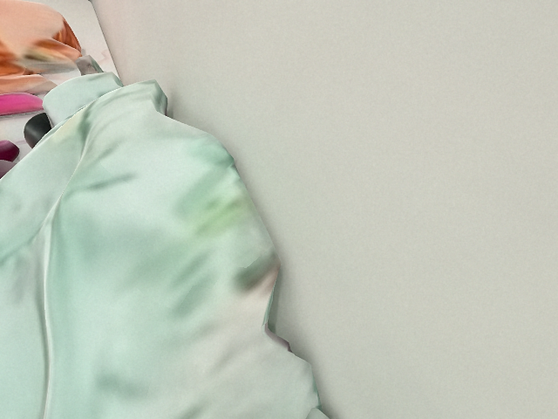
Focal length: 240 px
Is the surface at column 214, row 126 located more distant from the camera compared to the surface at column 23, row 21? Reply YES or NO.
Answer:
NO
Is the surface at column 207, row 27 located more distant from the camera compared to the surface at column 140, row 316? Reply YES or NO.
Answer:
YES
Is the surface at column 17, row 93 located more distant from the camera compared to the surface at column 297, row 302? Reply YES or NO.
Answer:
YES
